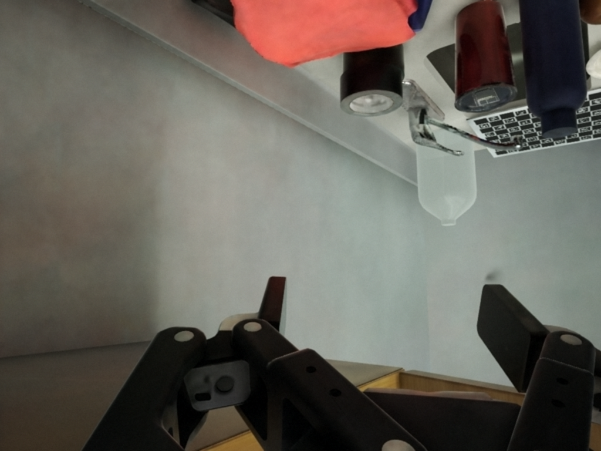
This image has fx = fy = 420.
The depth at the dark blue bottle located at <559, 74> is 0.558 metres.
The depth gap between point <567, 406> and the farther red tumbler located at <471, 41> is 0.547 metres.
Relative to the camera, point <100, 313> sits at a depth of 0.478 metres.
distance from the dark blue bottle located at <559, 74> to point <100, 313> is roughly 0.652 metres
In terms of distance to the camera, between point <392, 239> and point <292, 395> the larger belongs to point <392, 239>.
